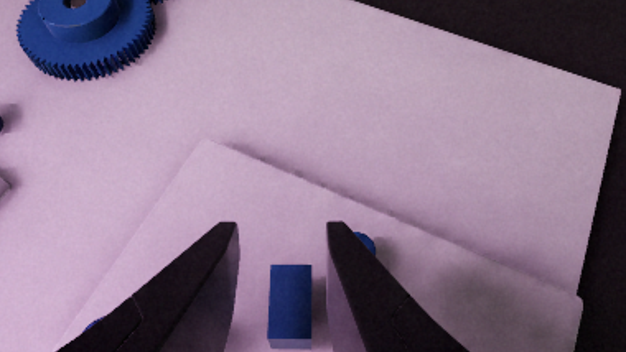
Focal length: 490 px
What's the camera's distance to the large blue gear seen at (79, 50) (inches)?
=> roughly 8.7 inches
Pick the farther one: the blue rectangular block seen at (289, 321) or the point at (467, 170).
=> the point at (467, 170)
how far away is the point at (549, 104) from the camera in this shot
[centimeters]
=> roughly 21.8 centimeters
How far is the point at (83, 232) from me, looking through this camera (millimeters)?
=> roughly 188 millimeters
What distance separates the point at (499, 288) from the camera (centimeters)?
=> roughly 16.4 centimeters
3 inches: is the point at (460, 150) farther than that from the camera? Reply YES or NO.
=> YES
